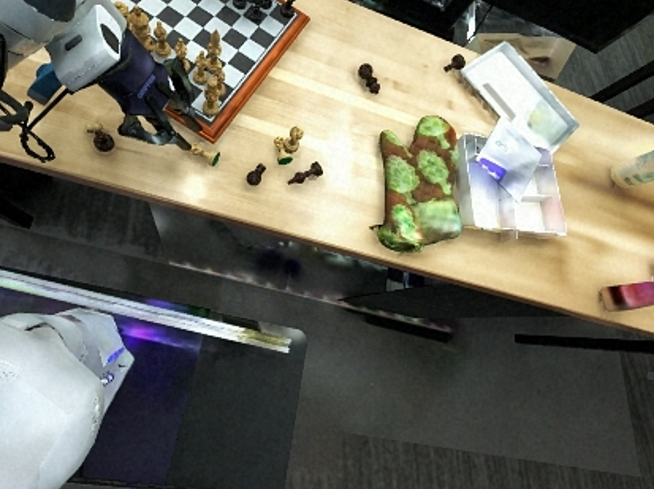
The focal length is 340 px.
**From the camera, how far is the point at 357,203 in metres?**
Around 0.663 m.

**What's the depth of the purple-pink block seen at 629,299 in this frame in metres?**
That's 0.776 m.

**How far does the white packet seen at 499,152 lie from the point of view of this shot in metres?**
Roughly 0.755 m from the viewpoint.

